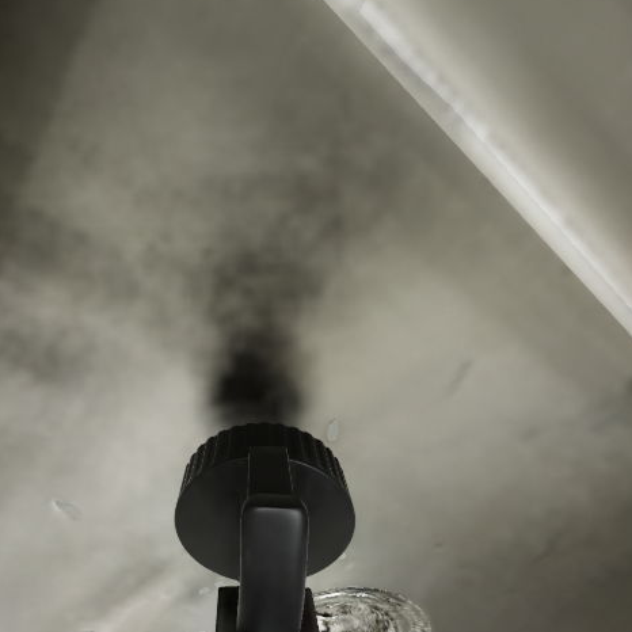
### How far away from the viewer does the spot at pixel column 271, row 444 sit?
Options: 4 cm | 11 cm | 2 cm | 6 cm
11 cm

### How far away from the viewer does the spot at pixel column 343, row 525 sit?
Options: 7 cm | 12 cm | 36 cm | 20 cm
12 cm

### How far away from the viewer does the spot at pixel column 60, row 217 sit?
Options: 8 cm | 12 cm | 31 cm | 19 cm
12 cm

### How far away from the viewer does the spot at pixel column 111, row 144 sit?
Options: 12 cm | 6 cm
12 cm

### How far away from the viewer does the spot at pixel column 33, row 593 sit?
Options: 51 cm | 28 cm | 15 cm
15 cm

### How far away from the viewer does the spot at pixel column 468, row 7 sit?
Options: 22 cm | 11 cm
11 cm

